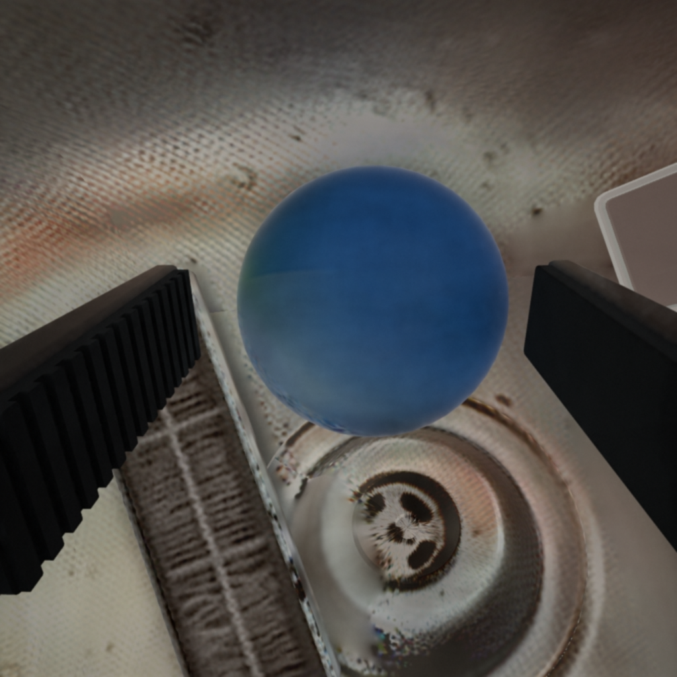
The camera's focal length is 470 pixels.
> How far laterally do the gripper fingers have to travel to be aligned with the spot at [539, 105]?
Right: 2.1in.
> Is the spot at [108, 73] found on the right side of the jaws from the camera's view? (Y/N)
N.
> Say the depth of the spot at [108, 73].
4.8in.
